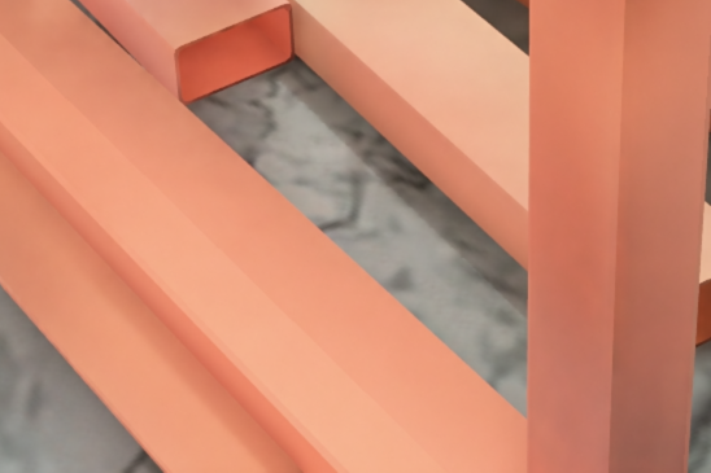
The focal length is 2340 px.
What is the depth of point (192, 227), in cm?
52.8
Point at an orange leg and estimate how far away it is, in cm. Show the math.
Position in the image: (605, 65)
Opposite edges: (528, 182), (705, 183)
Size in the image = √((705 - 528)² + (183 - 182)²) = 177 px
Physical size ≈ 2.9 cm
Distance = focal length × physical size / size in the image = 2340 × 2.9 / 177 = 38.3 cm
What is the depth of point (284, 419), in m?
0.48
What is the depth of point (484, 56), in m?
0.59
